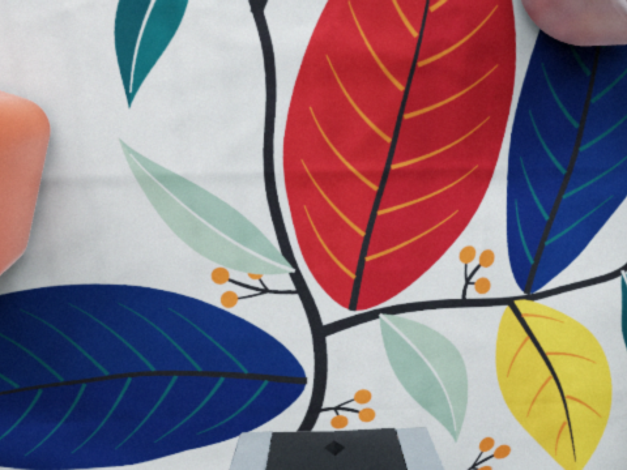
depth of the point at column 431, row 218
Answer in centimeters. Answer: Looks like 48.0 cm.
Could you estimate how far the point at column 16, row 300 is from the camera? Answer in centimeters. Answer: 47.7 cm from the camera.
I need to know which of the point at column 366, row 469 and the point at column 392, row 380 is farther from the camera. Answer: The point at column 392, row 380, I'd say.
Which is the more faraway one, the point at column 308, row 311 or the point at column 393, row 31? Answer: The farther one is the point at column 308, row 311.
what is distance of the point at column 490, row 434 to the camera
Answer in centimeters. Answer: 54.8 cm, roughly.
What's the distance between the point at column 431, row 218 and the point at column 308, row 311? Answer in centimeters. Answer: 13.5 cm
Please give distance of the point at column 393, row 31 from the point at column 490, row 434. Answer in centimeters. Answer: About 38.9 cm.
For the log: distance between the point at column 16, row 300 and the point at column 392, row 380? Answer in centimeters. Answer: approx 34.2 cm
